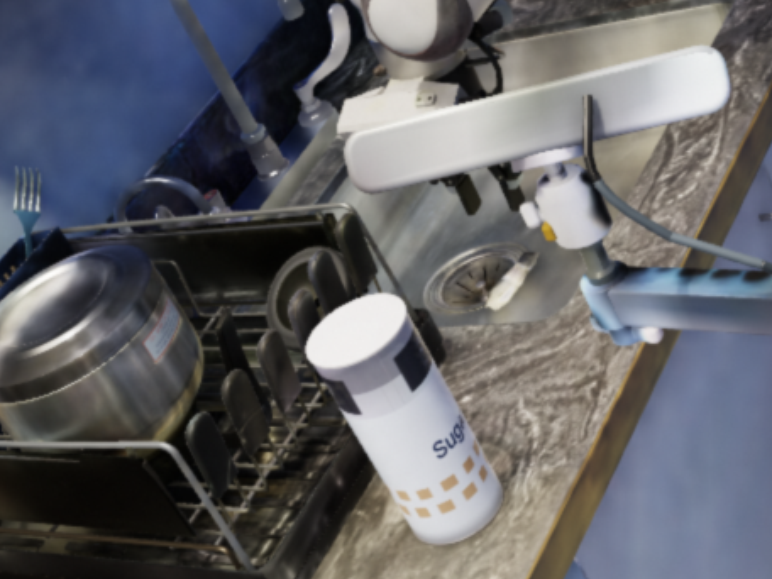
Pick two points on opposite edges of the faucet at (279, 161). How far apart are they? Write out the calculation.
Physical size ~ 6.8 cm
Opposite edges: (255, 143), (303, 179)
Apparent size = sqrt((303 - 255)**2 + (179 - 143)**2) = 60 px
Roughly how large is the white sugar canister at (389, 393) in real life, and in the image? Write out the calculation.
Physical size ~ 19.2 cm
Opposite edges: (342, 304), (467, 538)
Apparent size = sqrt((467 - 342)**2 + (538 - 304)**2) = 265 px
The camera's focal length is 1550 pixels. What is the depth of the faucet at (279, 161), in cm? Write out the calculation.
Depth = focal length * physical size / apparent size = 1550 * 6.8 / 60 = 175.7 cm
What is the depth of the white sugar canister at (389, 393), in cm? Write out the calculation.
Depth = focal length * physical size / apparent size = 1550 * 19.2 / 265 = 112.3 cm
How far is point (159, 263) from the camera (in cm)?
140.2
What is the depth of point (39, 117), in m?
1.527
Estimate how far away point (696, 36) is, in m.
1.649
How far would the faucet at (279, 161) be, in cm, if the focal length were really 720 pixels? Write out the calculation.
Depth = focal length * physical size / apparent size = 720 * 6.8 / 60 = 81.6 cm
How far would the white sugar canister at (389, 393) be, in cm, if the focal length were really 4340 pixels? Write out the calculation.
Depth = focal length * physical size / apparent size = 4340 * 19.2 / 265 = 314.4 cm
